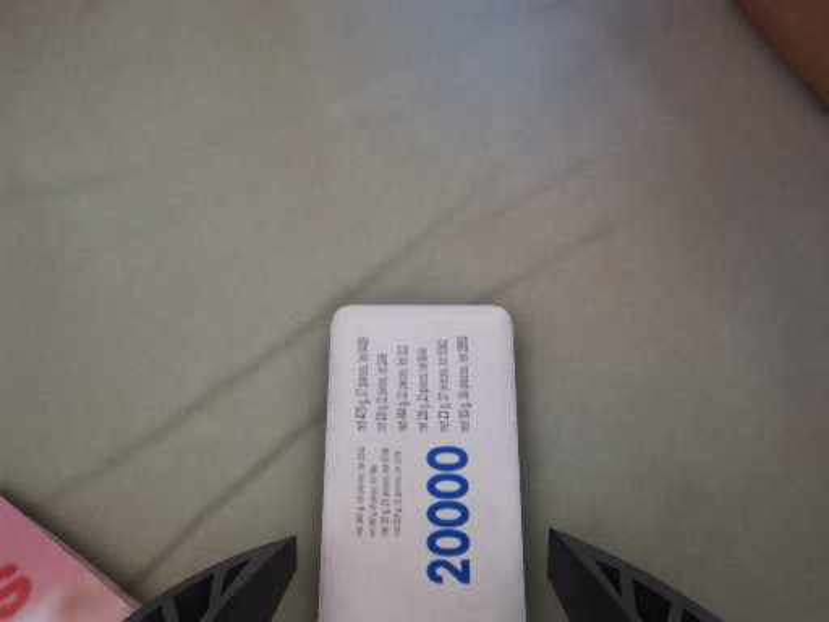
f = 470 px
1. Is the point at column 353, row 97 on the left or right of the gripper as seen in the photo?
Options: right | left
left
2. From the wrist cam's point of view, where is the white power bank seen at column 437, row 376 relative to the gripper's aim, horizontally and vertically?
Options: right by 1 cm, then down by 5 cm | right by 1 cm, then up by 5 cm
right by 1 cm, then up by 5 cm
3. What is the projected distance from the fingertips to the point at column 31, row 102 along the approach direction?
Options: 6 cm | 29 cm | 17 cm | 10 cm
10 cm
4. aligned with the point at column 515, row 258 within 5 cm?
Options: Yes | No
No
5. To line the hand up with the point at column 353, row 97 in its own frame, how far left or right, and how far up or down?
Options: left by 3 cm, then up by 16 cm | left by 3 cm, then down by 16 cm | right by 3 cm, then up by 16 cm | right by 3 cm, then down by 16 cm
left by 3 cm, then up by 16 cm
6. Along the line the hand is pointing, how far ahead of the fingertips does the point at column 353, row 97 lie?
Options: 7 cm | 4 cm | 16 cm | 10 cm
10 cm
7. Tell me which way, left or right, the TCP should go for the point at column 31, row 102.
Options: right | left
left
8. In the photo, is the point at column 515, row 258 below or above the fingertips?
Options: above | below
above
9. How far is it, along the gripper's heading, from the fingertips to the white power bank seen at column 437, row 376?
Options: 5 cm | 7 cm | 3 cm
3 cm
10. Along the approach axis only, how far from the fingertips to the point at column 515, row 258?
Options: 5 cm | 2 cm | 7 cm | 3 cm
7 cm
